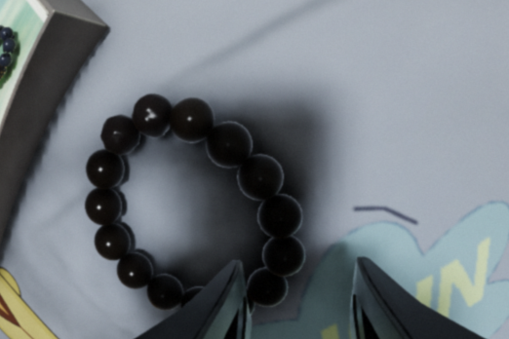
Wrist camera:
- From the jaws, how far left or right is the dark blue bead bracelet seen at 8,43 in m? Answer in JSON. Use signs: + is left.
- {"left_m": 0.127}
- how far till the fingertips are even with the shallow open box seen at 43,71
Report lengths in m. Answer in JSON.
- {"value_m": 0.014}
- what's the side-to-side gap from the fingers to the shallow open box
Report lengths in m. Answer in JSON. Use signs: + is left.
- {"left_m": 0.088}
